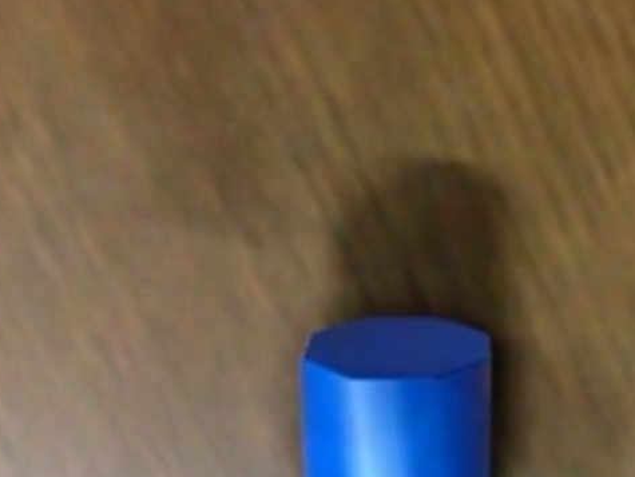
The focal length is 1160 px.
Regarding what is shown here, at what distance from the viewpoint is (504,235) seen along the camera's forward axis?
0.355 feet

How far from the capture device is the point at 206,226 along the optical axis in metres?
0.111

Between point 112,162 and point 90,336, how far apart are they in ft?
0.056

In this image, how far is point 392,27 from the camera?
106mm

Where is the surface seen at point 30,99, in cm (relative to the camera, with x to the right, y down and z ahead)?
(-2.6, -1.3, 11.1)

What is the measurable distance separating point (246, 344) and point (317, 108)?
0.93 inches

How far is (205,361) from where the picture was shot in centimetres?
11.4

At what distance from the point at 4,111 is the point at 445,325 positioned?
4.5 centimetres

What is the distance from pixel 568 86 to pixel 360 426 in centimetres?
3.7

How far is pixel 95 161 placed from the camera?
0.111m

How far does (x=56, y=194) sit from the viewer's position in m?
0.112

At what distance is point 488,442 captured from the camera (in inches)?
3.85

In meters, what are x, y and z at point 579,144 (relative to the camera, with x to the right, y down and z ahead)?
(0.024, -0.009, 0.106)

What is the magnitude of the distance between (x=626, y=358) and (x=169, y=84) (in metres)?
0.050

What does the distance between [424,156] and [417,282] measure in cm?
1.2

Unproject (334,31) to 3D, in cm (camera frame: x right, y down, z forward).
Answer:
(0.2, -1.9, 10.7)

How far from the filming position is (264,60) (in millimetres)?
108

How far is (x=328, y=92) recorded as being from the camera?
10.8cm
